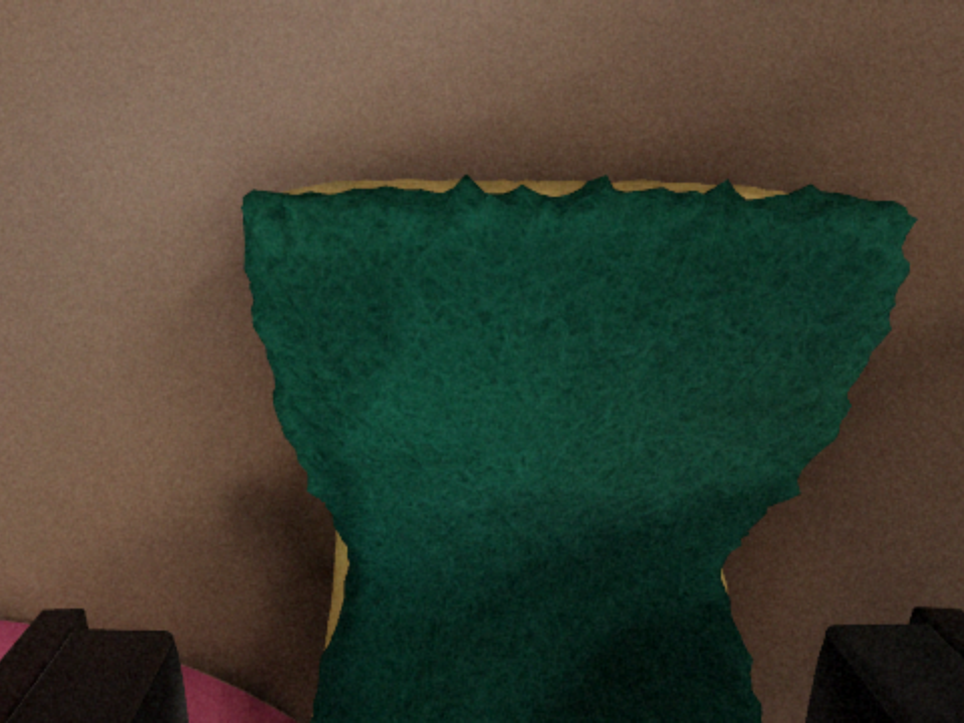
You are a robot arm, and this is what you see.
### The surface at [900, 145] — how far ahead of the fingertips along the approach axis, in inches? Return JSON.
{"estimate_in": 1.1}

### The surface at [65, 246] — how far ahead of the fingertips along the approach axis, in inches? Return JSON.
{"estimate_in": 1.2}

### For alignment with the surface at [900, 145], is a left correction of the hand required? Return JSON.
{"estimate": false}

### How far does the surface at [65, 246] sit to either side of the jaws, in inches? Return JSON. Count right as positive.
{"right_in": -2.4}

